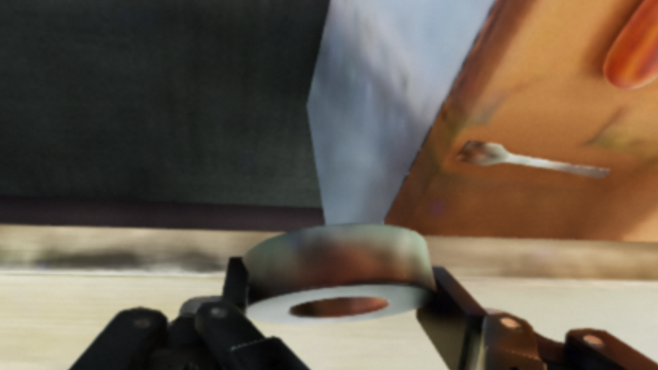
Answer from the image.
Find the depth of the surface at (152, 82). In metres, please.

It's roughly 0.928m from the lens.

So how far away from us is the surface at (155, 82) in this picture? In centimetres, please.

Looks like 93.0cm.

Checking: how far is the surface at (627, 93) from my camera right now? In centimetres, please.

The camera is 37.9cm from the surface at (627, 93).

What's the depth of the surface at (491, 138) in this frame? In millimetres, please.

About 395mm.

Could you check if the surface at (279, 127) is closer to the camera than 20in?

no

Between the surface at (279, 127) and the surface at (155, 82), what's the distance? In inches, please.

Roughly 11.9in in a straight line.

